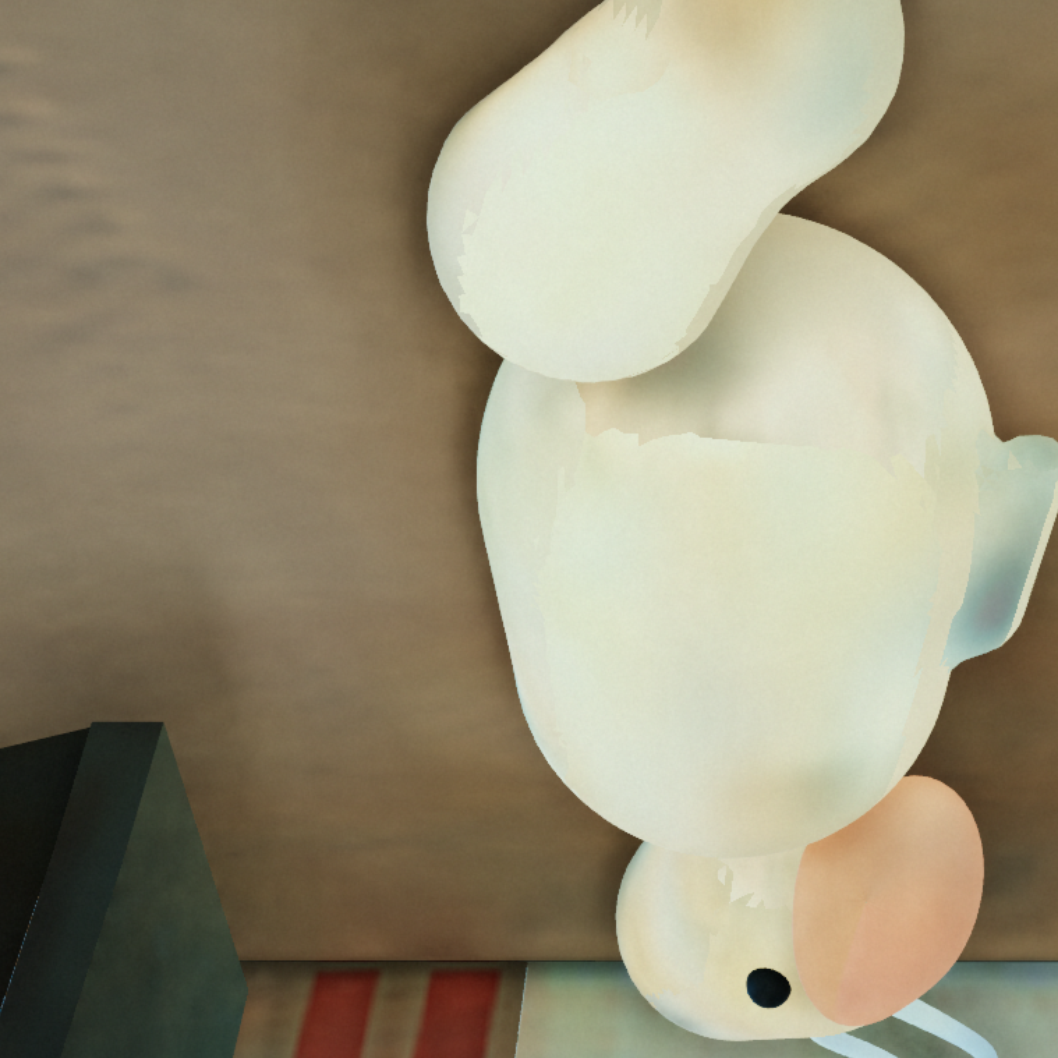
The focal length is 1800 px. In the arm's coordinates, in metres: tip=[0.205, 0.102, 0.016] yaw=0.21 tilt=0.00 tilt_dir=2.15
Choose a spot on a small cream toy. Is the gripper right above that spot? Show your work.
Small cream toy: at (700, 495)
Where the gripper would land: (711, 758)
Error right in the picture ≈ 0.000 m
Error up in the picture ≈ 0.018 m
Picture right, in the arm's axes = (cos(yaw), sin(yaw)) = (cos(0.21), sin(0.21)) = (0.978, 0.208)
Picture up, in the arm's axes = (-sin(yaw), cos(yaw)) = (-0.208, 0.978)
Move = error right · picture right + error up · picture up = 0.000 · (0.978, 0.208) + 0.018 · (-0.208, 0.978) = (-0.004, 0.018) m
Goal = tip + move = (0.205, 0.102) + (-0.004, 0.018) = (0.201, 0.120) m
Length of the move = √((-0.004)² + 0.018²) = 0.018 m
Lined up (within 0.02 m)? 0.018 < 0.02, so yes
